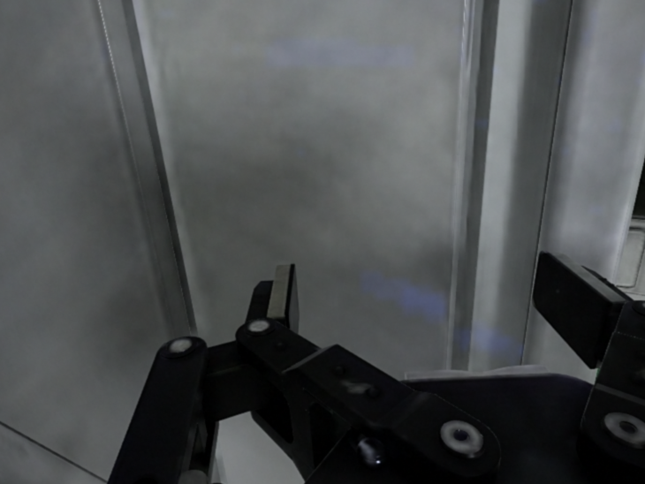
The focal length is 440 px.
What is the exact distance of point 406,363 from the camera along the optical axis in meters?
0.238

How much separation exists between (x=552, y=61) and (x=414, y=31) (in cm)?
5.5

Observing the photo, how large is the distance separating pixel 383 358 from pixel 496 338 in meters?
0.061

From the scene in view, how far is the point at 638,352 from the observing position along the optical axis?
0.088 metres

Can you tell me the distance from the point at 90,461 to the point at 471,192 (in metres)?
0.520

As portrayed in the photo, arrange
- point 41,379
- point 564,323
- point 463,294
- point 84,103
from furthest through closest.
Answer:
point 41,379 > point 84,103 > point 463,294 > point 564,323

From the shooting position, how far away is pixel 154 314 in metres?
0.332

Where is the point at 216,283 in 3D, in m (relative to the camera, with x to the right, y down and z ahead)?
(-0.070, 0.028, 0.286)

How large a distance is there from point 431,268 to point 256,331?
12.4 cm

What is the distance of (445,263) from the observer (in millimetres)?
206

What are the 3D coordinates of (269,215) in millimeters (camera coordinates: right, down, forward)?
(-29, -15, 244)

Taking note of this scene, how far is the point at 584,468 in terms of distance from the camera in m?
0.069

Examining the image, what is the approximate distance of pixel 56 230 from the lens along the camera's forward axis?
1.154 feet

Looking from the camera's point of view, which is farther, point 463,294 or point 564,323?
point 463,294

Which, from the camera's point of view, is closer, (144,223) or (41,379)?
(144,223)

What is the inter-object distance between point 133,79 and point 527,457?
286mm

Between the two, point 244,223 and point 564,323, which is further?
point 244,223

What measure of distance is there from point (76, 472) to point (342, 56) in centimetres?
57.9

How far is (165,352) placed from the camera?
0.103 m

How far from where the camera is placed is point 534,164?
0.610ft

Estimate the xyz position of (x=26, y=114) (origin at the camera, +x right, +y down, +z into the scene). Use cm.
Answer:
(-21.5, -9.3, 31.4)

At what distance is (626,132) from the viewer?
151 millimetres

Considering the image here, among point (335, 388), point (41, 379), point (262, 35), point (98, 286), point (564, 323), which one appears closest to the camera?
point (335, 388)
